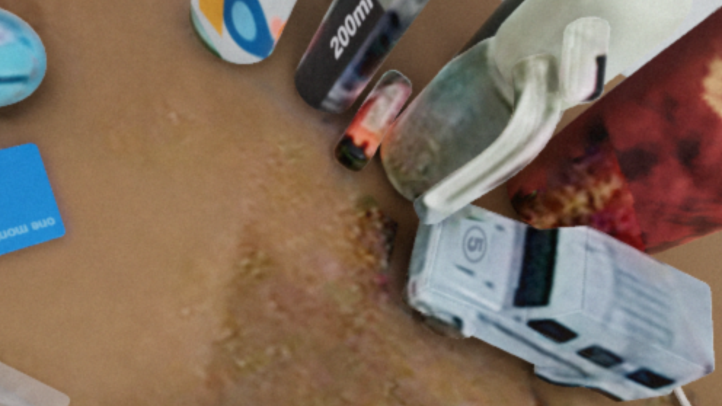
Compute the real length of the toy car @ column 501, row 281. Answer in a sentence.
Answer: From one end to the other, the toy car @ column 501, row 281 is roughly 16.2 centimetres.
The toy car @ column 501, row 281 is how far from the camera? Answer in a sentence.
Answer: Looking through the camera, the toy car @ column 501, row 281 is about 30.4 centimetres away.
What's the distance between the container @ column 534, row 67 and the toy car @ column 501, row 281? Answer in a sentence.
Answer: The toy car @ column 501, row 281 lies at a distance from the container @ column 534, row 67 of about 12.0 centimetres.
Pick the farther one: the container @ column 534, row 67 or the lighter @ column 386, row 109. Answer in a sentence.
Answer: Measured from the camera, the farther of the container @ column 534, row 67 and the lighter @ column 386, row 109 is the lighter.
